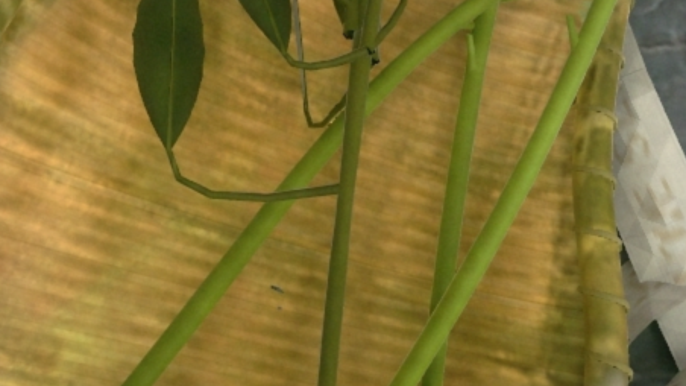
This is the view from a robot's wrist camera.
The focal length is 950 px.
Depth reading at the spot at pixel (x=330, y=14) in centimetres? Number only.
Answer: 24.4
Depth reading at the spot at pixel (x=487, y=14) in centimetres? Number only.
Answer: 22.6
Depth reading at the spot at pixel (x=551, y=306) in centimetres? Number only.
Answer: 23.0
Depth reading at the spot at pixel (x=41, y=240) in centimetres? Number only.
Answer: 22.1
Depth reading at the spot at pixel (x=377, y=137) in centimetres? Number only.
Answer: 24.7
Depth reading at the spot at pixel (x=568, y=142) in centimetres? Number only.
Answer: 23.9
